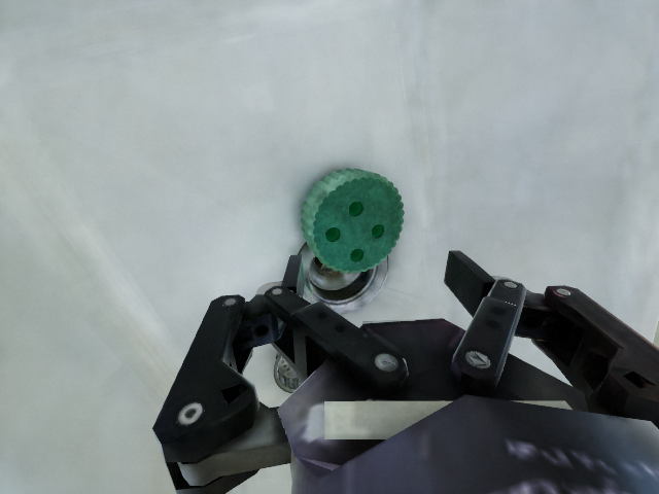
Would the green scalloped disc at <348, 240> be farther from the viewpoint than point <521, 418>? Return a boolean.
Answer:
True
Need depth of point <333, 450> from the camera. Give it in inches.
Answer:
2.4
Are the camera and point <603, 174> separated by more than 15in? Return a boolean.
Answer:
False
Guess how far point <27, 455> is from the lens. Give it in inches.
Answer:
5.6
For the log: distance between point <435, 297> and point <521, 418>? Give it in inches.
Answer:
13.3
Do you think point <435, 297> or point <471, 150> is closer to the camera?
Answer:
point <471, 150>
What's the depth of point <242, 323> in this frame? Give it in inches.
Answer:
4.2
